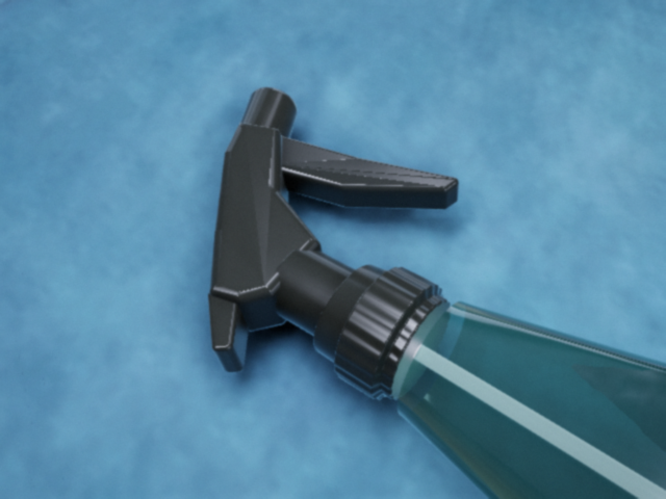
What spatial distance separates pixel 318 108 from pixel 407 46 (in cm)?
4.0

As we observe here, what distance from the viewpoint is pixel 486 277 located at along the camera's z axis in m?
0.191

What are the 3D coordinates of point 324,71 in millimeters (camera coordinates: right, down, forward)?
(-3, -57, 226)

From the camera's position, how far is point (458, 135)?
0.704 ft

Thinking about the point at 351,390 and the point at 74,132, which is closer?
the point at 351,390

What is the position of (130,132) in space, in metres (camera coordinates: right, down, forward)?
(-0.061, -0.035, 0.212)

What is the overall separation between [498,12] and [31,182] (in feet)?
0.526

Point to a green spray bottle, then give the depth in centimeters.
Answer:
(573, 428), 12.6 centimeters

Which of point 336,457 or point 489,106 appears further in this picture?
point 489,106

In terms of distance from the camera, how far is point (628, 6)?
0.803 ft

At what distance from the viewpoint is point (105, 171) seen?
20.5 centimetres

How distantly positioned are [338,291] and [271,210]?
0.032m

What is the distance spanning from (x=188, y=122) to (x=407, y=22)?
0.269 feet

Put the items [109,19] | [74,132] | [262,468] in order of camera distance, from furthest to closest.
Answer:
[109,19], [74,132], [262,468]

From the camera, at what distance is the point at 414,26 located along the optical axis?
237 millimetres

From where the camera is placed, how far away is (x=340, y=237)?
19.6cm

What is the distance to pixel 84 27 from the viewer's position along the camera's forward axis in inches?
9.18

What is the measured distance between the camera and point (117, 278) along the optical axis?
18.8 cm
